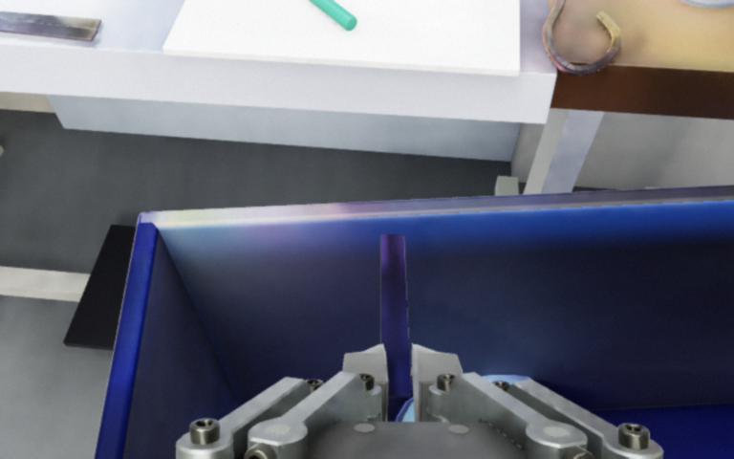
The camera sees the dark thin strip seen at column 391, row 283 at a depth of 256 mm.
Measured from the camera, the green pen seen at column 331, row 10 is 370 mm away.
The camera depth at the brown string seen at column 555, row 61 is 357 mm.
From the lens, the surface at column 356, row 404 is about 150 mm away.
